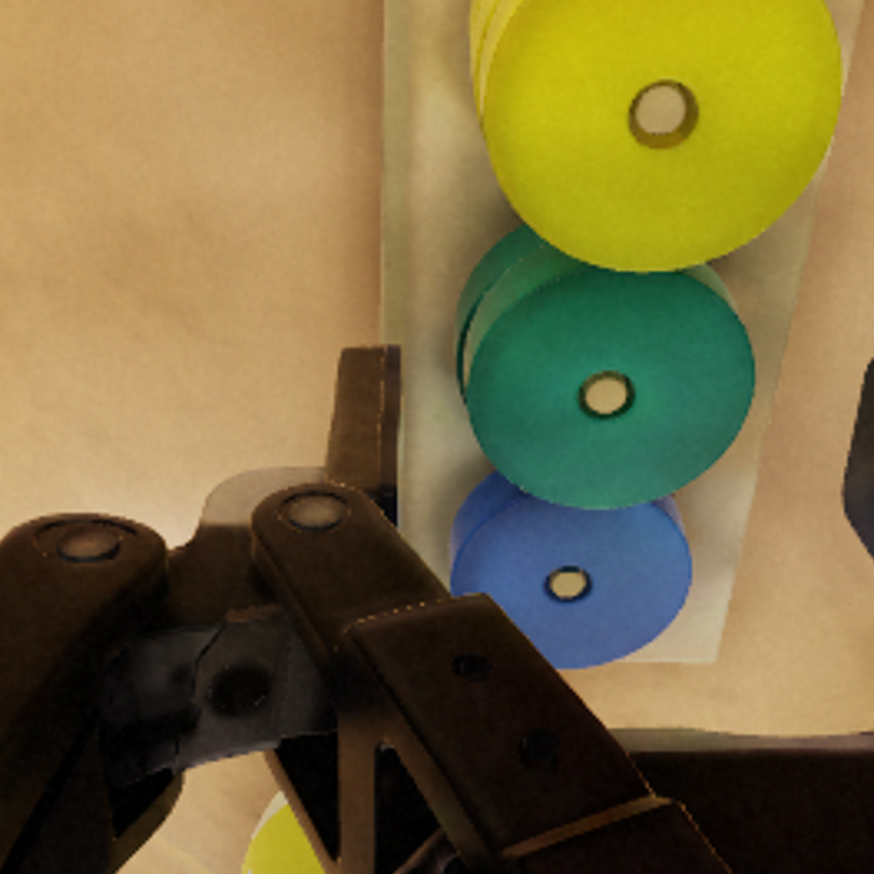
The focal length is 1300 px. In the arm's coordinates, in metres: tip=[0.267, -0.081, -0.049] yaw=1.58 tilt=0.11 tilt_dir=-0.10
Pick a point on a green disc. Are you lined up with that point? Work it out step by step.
Green disc: at (524, 243)
Going straight down, the gripper lands at: (613, 396)
Gap right in the picture: about -0.012 m
Gap up in the picture: about 0.014 m
Picture right, in the arm's axes = (cos(yaw), sin(yaw)) = (cos(1.58), sin(1.58)) = (-0.009, 1.000)
Picture up, in the arm's axes = (-sin(yaw), cos(yaw)) = (-1.000, -0.009)
Move = gap right * picture right + gap up * picture up = -0.012 * (-0.009, 1.000) + 0.014 * (-1.000, -0.009) = (-0.014, -0.012) m
New position = tip + move = (0.267, -0.081) + (-0.014, -0.012) = (0.253, -0.093) m
Length of the move = sqrt((-0.014)^2 + (-0.012)^2) = 0.018 m
Lined up (within 0.02 m)? 0.018 < 0.02, so yes
